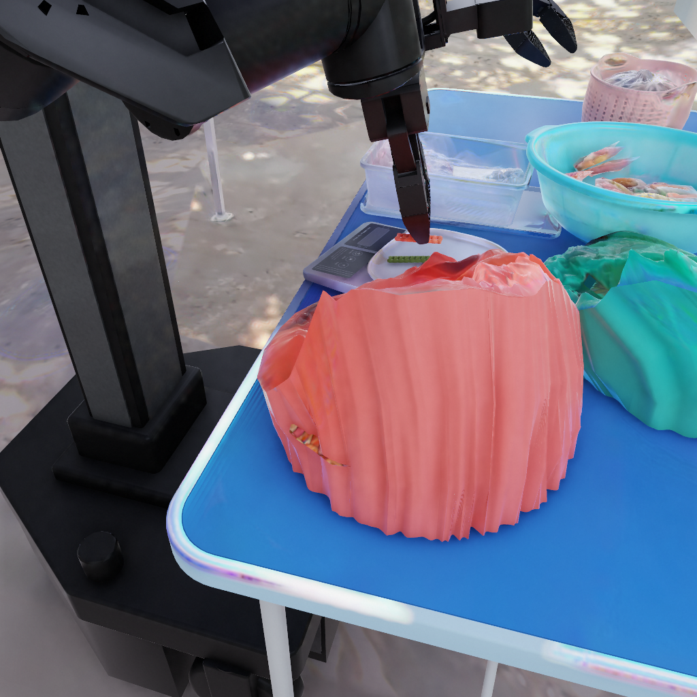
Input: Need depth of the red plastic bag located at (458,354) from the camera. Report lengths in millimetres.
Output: approximately 433 millimeters
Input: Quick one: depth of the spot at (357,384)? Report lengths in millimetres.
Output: approximately 466 millimeters
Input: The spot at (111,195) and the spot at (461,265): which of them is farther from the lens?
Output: the spot at (111,195)
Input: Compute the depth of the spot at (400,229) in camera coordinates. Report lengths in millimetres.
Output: approximately 860 millimeters
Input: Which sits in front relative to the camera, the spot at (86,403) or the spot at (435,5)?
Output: the spot at (435,5)
